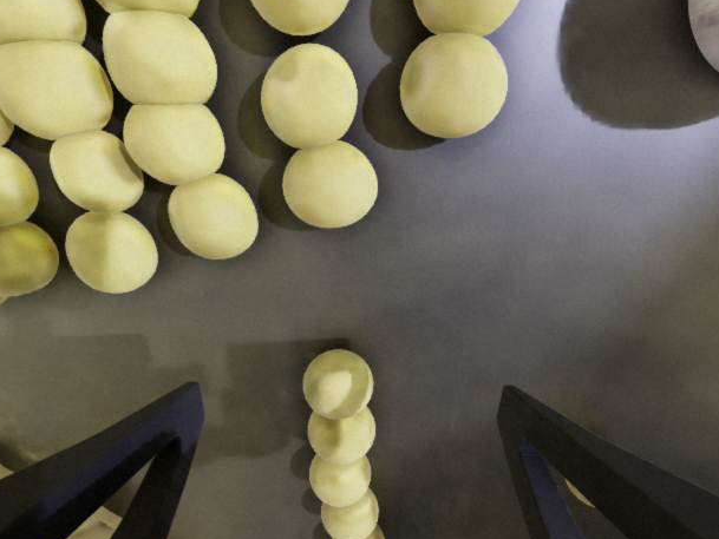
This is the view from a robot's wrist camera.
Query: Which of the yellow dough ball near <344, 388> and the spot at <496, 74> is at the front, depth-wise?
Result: the spot at <496, 74>
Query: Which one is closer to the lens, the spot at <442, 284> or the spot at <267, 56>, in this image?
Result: the spot at <267, 56>
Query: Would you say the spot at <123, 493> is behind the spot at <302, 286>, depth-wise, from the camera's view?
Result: yes
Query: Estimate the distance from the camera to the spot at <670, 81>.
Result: 5.2 in
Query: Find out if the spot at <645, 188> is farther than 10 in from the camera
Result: no
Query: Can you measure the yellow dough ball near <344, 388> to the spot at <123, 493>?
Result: 7.0 in
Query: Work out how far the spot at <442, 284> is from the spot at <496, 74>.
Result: 3.4 in
